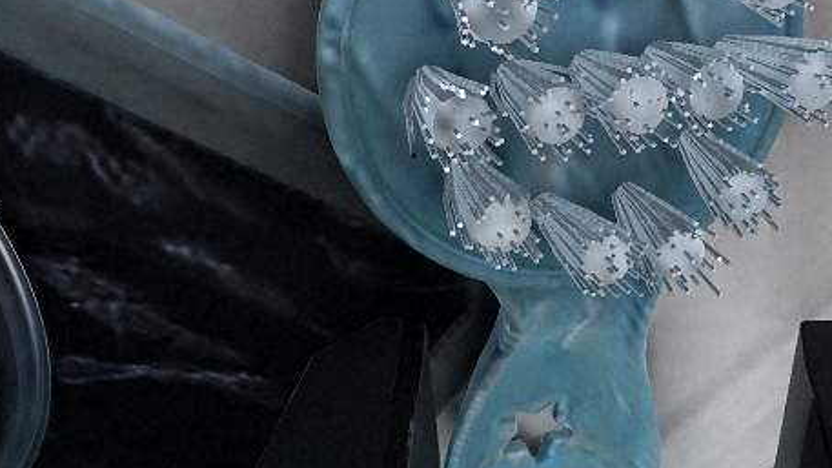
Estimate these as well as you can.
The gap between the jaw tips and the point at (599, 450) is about 2.8 cm.
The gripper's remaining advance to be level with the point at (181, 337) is 1.0 cm.
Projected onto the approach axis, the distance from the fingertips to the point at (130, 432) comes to 1.0 cm.
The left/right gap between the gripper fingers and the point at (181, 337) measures 4.9 cm left.
